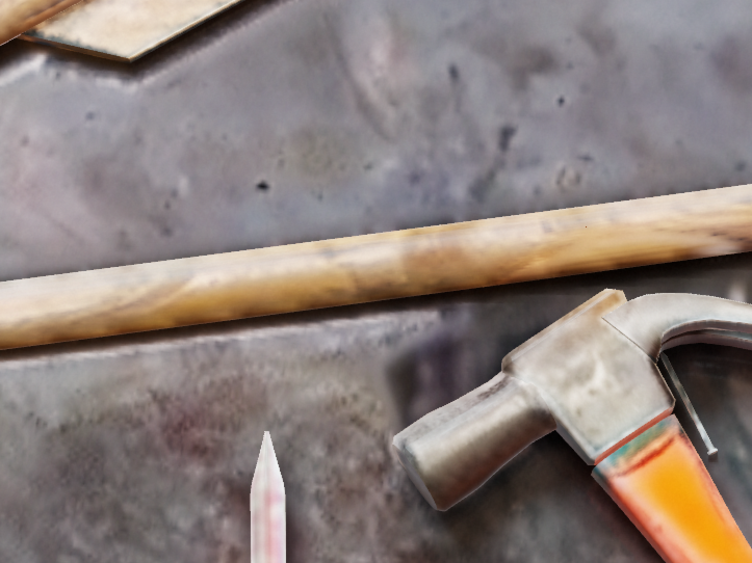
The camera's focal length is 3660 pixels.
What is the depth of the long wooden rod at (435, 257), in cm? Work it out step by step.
Real span: about 1.8 cm
Edge pixels: (431, 226), (440, 292)
Apparent span = sqrt((440 - 431)^2 + (292 - 226)^2) = 67 px
Distance from the camera = focal length * real span / apparent span = 3660 * 1.8 / 67 = 98.3 cm
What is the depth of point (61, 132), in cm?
98.1
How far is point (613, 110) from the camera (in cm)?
98.7
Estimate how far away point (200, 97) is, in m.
0.985
